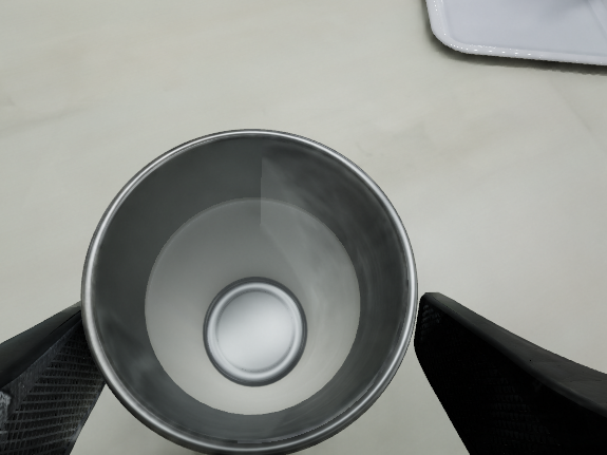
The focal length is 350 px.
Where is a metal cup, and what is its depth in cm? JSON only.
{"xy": [203, 250], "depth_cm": 13.2}
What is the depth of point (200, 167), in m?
0.12
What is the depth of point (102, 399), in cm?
18.5
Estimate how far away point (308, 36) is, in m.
0.33
